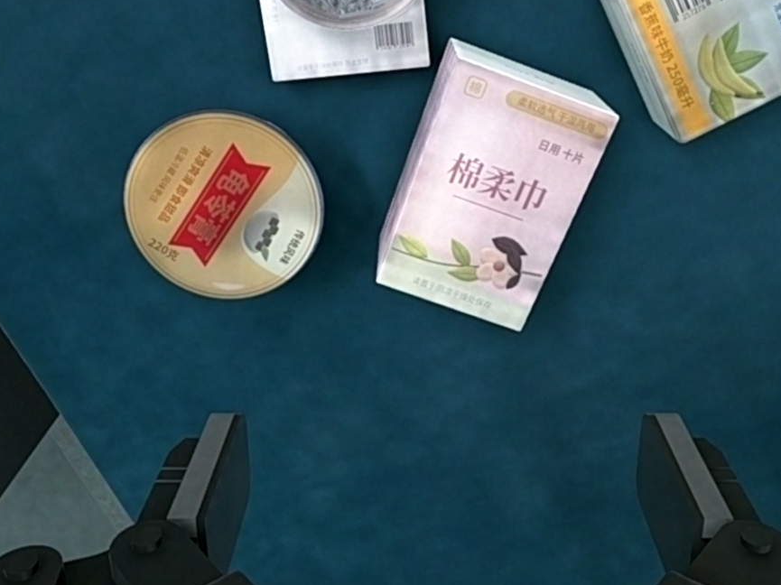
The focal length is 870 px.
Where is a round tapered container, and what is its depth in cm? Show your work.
Pixel: (226, 177)
Endpoints: (152, 133), (294, 275)
Span in the image = √((294 - 152)² + (275 - 133)²) = 201 px
True span ≈ 7.7 cm
Depth = focal length · true span / span in the image = 870 · 7.7 / 201 = 33.3 cm
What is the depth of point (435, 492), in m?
0.439
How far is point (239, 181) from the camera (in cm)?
33.3
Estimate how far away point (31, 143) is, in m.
0.379
